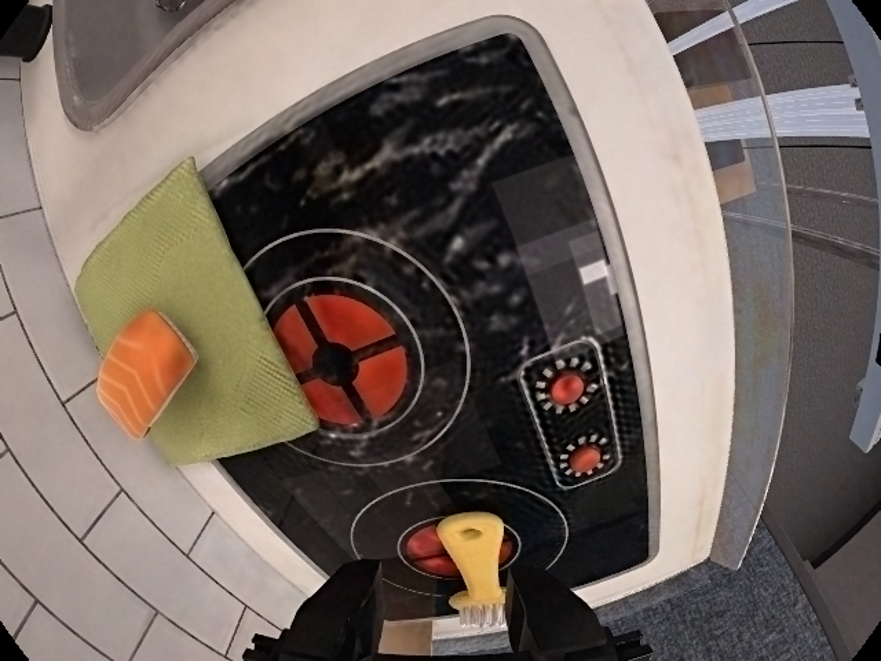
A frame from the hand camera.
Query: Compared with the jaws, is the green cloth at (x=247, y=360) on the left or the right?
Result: Left.
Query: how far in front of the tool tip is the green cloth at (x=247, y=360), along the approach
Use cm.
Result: 1.6 cm.
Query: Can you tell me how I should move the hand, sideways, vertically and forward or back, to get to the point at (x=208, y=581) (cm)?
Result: 12.7 cm to the left, 5.3 cm down, 3.5 cm forward.
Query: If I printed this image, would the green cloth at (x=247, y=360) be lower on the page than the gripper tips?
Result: No.
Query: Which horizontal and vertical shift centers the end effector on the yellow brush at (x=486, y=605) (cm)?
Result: 2.2 cm to the right, 5.7 cm down.
